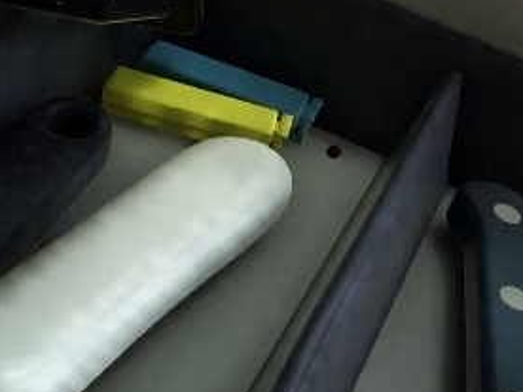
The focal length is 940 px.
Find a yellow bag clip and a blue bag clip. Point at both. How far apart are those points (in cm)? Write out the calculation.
Yellow bag clip: pixel (124, 88), depth ≈ 27.2 cm
Blue bag clip: pixel (198, 72), depth ≈ 28.6 cm
Gap in the image plane ≈ 2.1 cm
Depth gap = 28.6 - 27.2 = 1.4 cm
Straight-line distance = √(gap in the image plane² + depth gap²) = √(2.1² + 1.4²) = 2.5 cm
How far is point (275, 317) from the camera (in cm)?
22.7
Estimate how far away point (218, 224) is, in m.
0.223
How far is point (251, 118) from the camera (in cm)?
27.3
